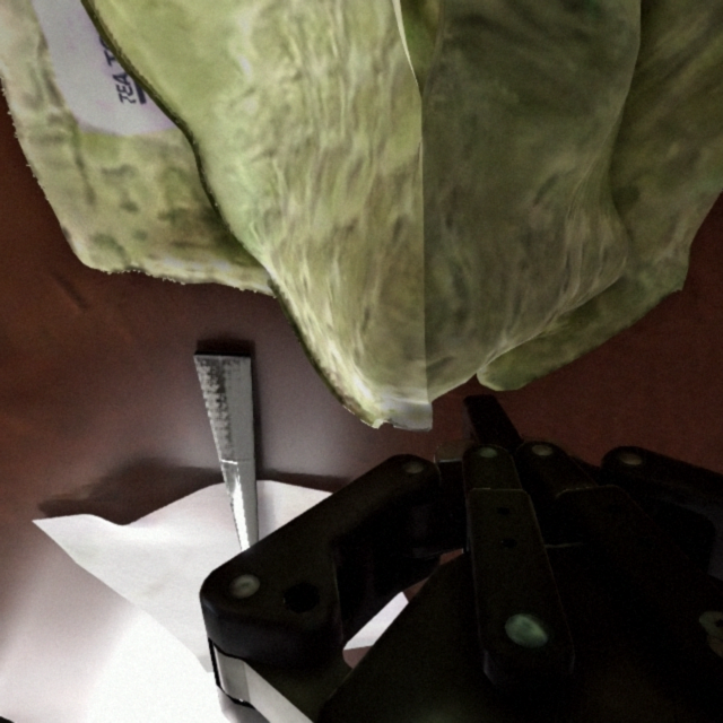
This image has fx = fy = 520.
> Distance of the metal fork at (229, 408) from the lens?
17.6 cm
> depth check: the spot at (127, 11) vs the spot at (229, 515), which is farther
the spot at (229, 515)
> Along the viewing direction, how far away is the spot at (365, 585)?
10.6 cm
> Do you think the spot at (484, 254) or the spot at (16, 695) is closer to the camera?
the spot at (484, 254)
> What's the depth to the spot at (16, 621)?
30.0 cm
